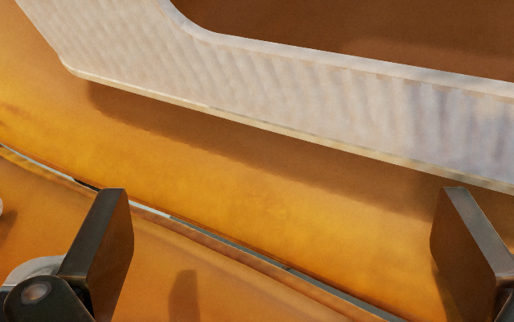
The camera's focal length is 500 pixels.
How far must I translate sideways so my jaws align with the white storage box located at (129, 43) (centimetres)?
left: 4.7 centimeters
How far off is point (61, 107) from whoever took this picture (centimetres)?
~23.4 centimeters
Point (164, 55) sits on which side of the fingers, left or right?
left
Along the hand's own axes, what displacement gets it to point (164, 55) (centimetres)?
left: 3.6 centimeters, up: 3.6 centimeters, forward: 2.1 centimeters
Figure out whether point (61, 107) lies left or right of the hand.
left
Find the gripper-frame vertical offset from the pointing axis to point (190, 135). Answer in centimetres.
down: 1.0 centimeters
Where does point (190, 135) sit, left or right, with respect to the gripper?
left
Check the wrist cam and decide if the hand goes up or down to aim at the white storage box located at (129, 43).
up
